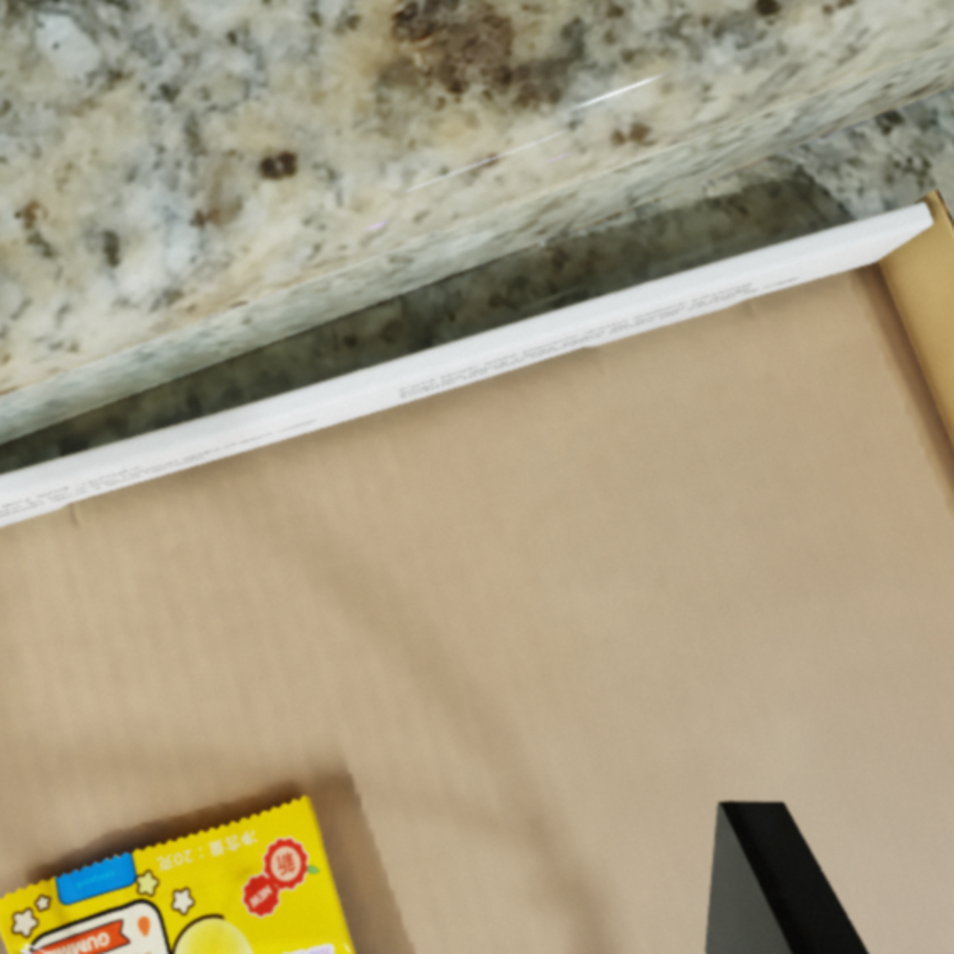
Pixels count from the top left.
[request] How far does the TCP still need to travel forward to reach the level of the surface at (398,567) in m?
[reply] 0.162
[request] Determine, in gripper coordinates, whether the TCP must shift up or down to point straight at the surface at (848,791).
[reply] down
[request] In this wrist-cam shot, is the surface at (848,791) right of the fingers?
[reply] Yes.
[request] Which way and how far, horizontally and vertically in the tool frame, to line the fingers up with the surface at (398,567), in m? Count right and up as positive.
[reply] 0.015, -0.043
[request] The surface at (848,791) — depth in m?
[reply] 0.294
